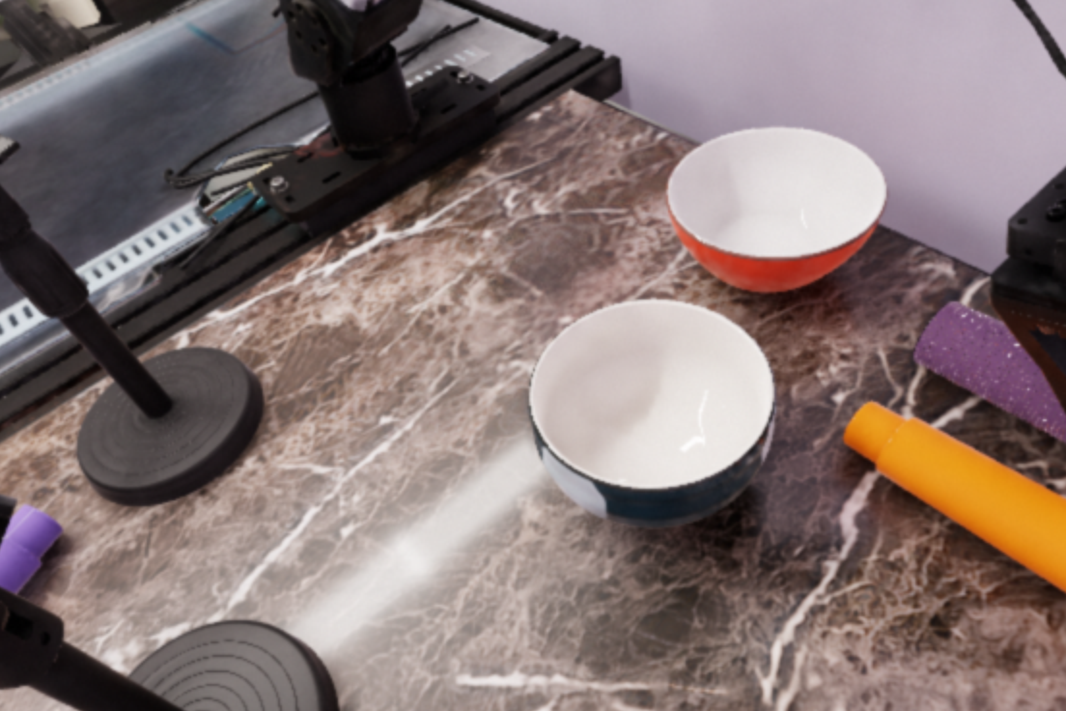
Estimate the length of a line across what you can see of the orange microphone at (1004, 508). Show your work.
Physical size: about 3.1 cm
Edge pixels: (985, 539), (1024, 477)
Size in pixels = sqrt((1024 - 985)^2 + (539 - 477)^2) = 73 px
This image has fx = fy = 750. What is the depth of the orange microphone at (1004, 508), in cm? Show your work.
Distance from the camera = focal length * physical size / size in pixels = 750 * 3.1 / 73 = 31.8 cm
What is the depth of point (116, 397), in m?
0.462
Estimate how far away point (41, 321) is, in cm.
54.2
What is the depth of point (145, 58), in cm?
79.9
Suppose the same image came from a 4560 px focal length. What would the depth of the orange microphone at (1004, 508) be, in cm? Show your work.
Distance from the camera = focal length * physical size / size in pixels = 4560 * 3.1 / 73 = 193.6 cm
